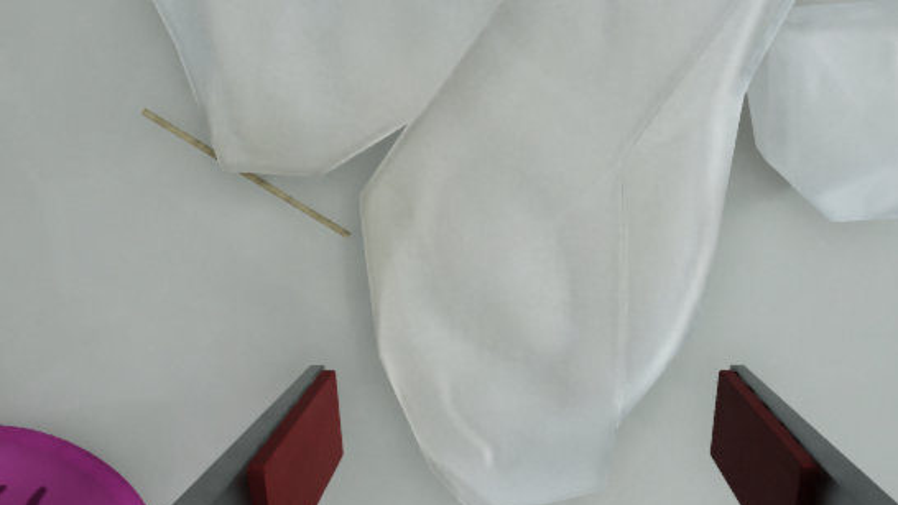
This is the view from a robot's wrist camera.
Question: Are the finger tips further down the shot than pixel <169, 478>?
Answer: No.

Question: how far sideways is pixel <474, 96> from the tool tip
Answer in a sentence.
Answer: The lateral shift required before the jaws line up with pixel <474, 96> is 0.5 in to the left.

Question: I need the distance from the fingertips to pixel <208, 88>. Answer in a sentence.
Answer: The Euclidean distance from the gripper fingertips to pixel <208, 88> is 4.2 in.

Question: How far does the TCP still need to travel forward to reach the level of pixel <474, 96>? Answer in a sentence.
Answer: Along where the gripper points, the separation between its tips and pixel <474, 96> is 0.2 in.

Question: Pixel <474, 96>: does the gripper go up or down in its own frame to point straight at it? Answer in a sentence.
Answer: For pointing at pixel <474, 96>, the required vertical shift in the tool frame is up.

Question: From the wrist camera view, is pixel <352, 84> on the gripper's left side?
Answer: yes

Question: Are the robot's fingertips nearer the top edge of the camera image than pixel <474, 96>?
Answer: No.

